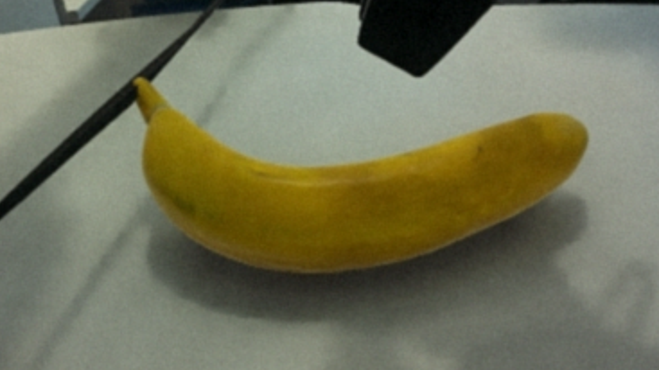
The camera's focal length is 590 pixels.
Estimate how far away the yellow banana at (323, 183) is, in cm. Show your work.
Actual size ≈ 15.0 cm
Edges: (142, 168), (536, 202)
Apparent size = √((536 − 142)² + (202 − 168)²) = 395 px
Distance = focal length × actual size / apparent size = 590 × 15.0 / 395 = 22.4 cm
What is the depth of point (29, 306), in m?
0.213
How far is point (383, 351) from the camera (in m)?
0.184
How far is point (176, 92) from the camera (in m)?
0.357
